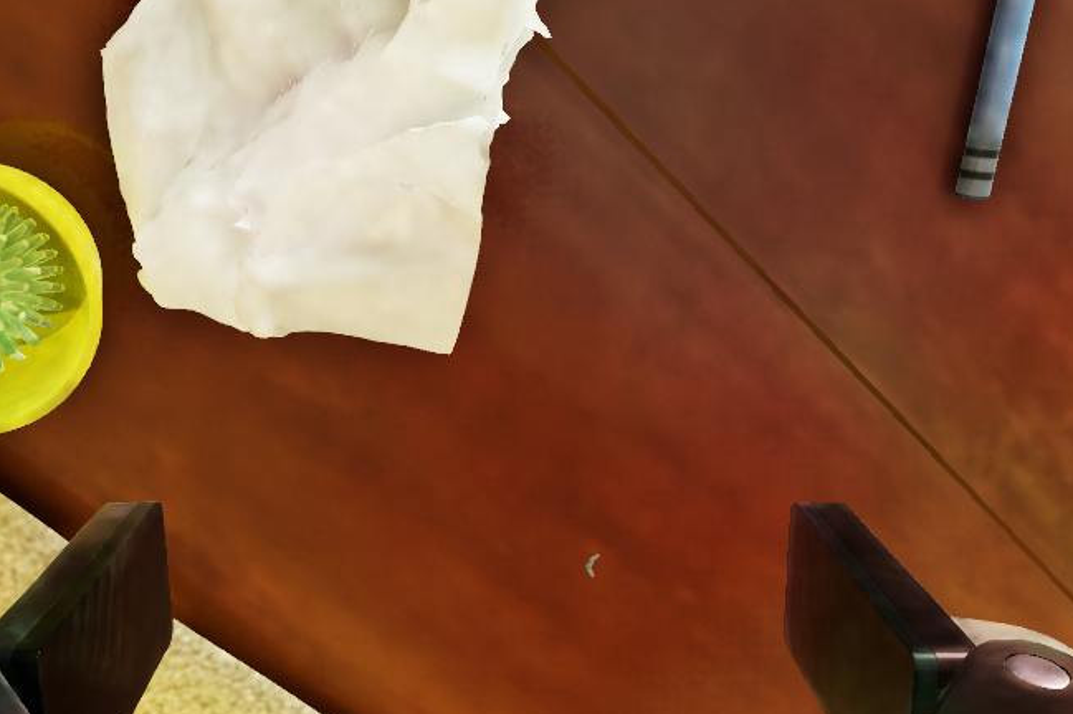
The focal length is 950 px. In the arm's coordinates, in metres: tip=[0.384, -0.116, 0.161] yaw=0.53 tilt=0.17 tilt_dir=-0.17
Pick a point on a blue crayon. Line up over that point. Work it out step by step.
Blue crayon: at (1002, 33)
Where the gripper would land: (424, 312)
Error right in the picture ≈ 0.142 m
Error up in the picture ≈ 0.068 m
Picture right, in the arm's axes = (cos(yaw), sin(yaw)) = (cos(0.53), sin(0.53)) = (0.863, 0.506)
Picture up, in the arm's axes = (-sin(yaw), cos(yaw)) = (-0.506, 0.863)
Move = error right × picture right + error up × picture up = 0.142 × (0.863, 0.506) + 0.068 × (-0.506, 0.863) = (0.088, 0.131) m
Target = tip + move = (0.384, -0.116) + (0.088, 0.131) = (0.472, 0.015) m
Length of the move = √(0.088² + 0.131²) = 0.158 m
Lined up before moving (within 0.02 m)? 0.158 ≥ 0.02, so no
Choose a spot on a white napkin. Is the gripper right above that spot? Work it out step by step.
White napkin: at (351, 149)
Where the gripper would land: (424, 312)
Error right in the picture ≈ -0.016 m
Error up in the picture ≈ 0.050 m
Picture right, in the arm's axes = (cos(yaw), sin(yaw)) = (cos(0.53), sin(0.53)) = (0.863, 0.506)
Picture up, in the arm's axes = (-sin(yaw), cos(yaw)) = (-0.506, 0.863)
Move = error right × picture right + error up × picture up = -0.016 × (0.863, 0.506) + 0.050 × (-0.506, 0.863) = (-0.039, 0.035) m
Target = tip + move = (0.384, -0.116) + (-0.039, 0.035) = (0.345, -0.081) m
Length of the move = √((-0.039)² + 0.035²) = 0.052 m
Lined up (within 0.02 m)? 0.052 ≥ 0.02, so no
